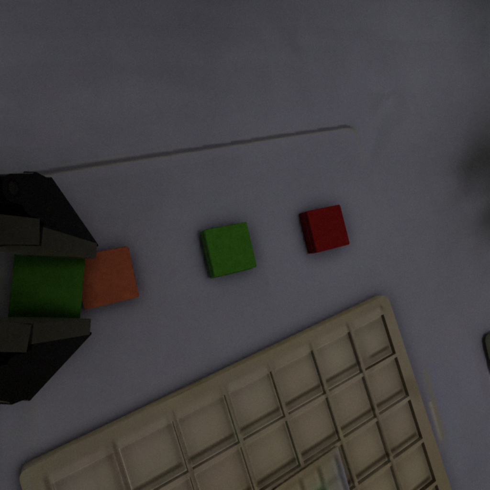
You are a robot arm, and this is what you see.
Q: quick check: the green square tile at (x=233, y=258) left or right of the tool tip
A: right
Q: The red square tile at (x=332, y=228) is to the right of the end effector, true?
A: yes
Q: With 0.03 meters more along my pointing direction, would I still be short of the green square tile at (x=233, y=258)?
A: yes
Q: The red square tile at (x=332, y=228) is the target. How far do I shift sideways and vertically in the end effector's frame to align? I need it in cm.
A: 11.8 centimeters right / 3.9 centimeters up
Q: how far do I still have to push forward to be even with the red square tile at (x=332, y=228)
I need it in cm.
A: 9.7 centimeters
